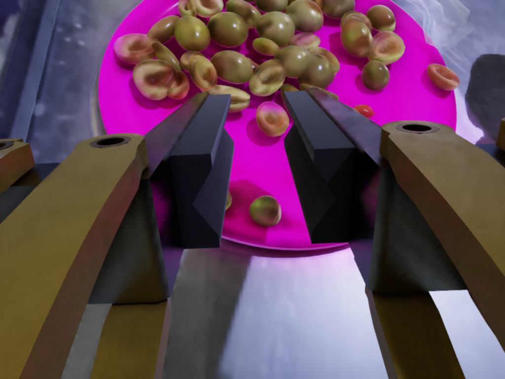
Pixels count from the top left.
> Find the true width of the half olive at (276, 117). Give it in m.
About 0.017m
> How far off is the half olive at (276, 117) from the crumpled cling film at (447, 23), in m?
About 0.110m
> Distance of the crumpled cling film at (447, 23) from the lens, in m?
About 0.190m
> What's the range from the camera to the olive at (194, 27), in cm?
About 17.5cm
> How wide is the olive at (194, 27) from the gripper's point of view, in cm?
About 2.0cm
